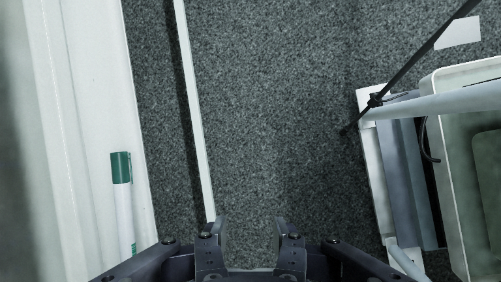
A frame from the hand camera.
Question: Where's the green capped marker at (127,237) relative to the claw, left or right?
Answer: left

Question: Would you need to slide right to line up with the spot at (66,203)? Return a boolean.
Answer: false

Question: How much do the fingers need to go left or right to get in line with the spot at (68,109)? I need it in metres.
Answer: left by 0.20 metres

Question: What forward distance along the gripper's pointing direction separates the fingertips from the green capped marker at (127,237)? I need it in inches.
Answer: 3 inches

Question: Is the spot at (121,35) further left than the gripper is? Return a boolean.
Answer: true

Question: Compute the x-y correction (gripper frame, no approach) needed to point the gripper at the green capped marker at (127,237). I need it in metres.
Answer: left by 0.13 metres / down by 0.04 metres

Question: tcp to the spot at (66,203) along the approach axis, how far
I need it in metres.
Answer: 0.09 metres

